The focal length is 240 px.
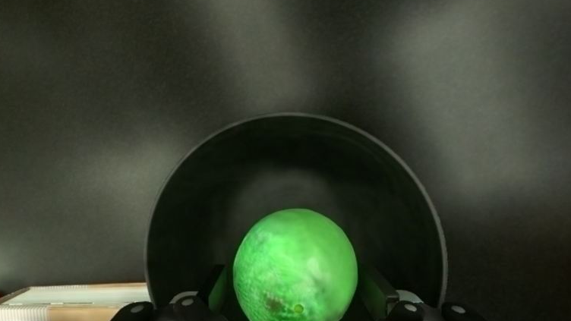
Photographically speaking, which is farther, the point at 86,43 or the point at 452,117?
the point at 86,43

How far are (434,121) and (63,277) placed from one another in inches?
13.96

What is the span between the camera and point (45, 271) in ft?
0.706

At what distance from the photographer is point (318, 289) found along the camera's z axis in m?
0.111

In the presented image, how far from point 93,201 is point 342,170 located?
8.84 inches

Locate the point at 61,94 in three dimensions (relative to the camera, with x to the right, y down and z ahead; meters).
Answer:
(-0.205, -0.059, 0.222)

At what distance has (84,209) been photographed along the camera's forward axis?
214mm

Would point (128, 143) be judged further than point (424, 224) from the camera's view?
Yes

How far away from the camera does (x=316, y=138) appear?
0.156 m

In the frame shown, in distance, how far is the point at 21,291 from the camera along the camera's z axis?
20.9 centimetres

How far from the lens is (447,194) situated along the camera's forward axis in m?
0.181

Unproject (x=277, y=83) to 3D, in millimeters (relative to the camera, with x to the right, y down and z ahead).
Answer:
(-6, -62, 200)

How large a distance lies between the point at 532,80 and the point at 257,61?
20.4 cm

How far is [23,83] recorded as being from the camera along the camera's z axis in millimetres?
227

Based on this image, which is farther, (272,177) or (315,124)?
(272,177)

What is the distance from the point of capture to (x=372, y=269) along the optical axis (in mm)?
136

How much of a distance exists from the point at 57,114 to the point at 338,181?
0.261 m
